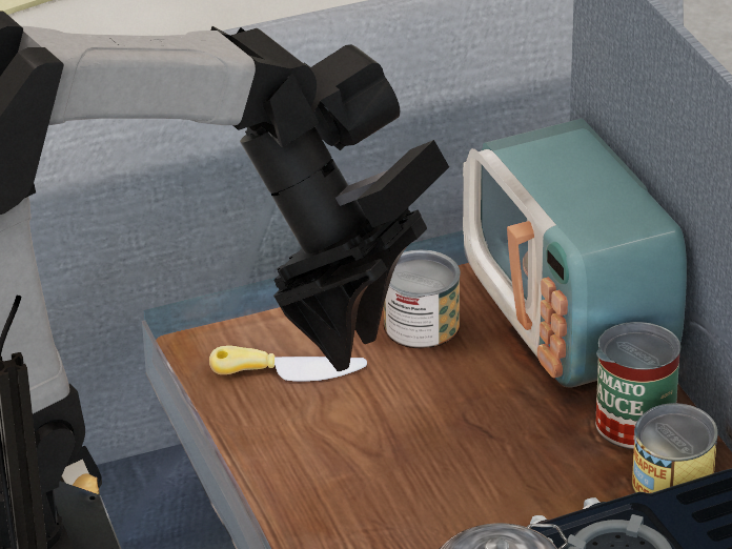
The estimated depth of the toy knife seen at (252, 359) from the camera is 2.3 m.
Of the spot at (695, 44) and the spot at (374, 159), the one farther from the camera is the spot at (374, 159).
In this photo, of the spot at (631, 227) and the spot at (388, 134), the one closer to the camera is the spot at (631, 227).
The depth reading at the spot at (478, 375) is 2.3 m.
